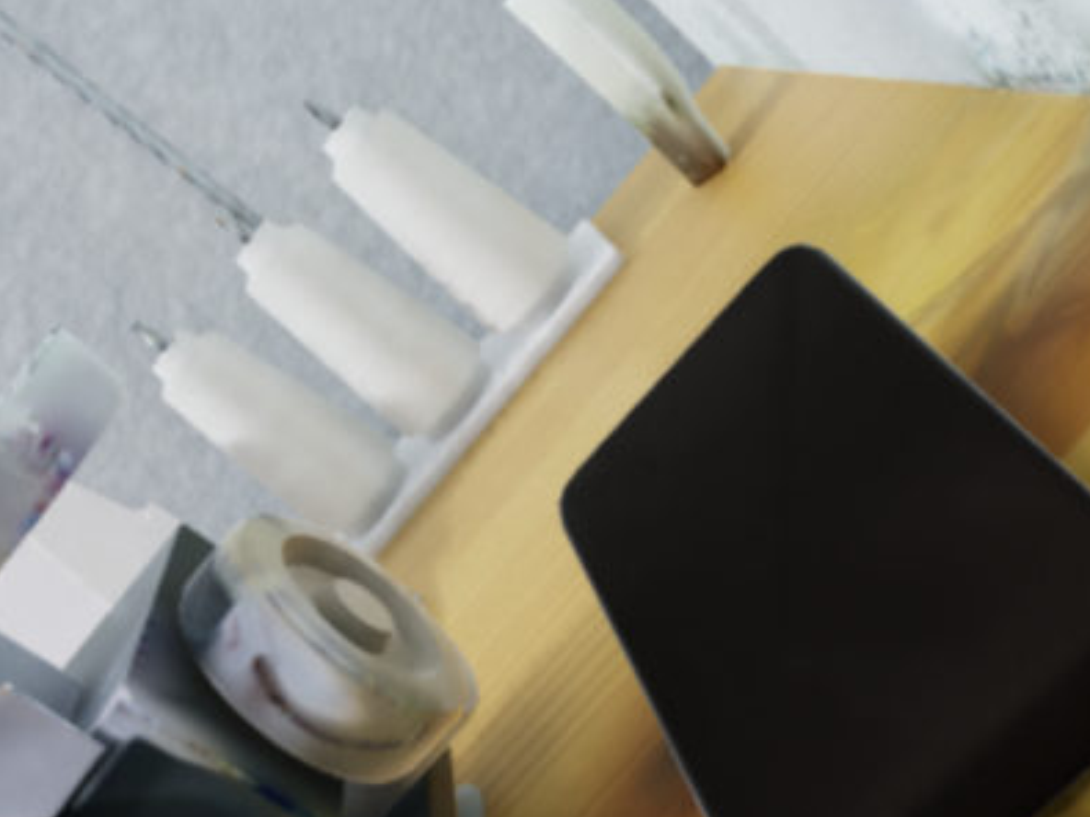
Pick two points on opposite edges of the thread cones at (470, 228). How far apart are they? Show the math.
True span ≈ 11.5 cm
Edges: (349, 110), (554, 311)
Apparent span = √((554 − 349)² + (311 − 110)²) = 287 px
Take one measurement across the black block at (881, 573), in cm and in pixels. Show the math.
True span ≈ 8.1 cm
Edges: (687, 783), (1020, 425)
Apparent span = √((1020 − 687)² + (783 − 425)²) = 489 px
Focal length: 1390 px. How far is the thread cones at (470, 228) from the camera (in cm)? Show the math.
Distance = focal length × true span ÷ apparent span = 1390 × 11.5 ÷ 287 = 55.7 cm
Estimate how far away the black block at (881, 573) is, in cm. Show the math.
Distance = focal length × true span ÷ apparent span = 1390 × 8.1 ÷ 489 = 23.0 cm
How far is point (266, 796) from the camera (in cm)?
23.7
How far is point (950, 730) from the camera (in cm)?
20.5
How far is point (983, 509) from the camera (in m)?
0.220
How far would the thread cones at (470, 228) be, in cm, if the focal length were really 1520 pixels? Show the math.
Distance = focal length × true span ÷ apparent span = 1520 × 11.5 ÷ 287 = 60.9 cm
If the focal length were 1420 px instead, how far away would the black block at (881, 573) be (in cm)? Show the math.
Distance = focal length × true span ÷ apparent span = 1420 × 8.1 ÷ 489 = 23.5 cm
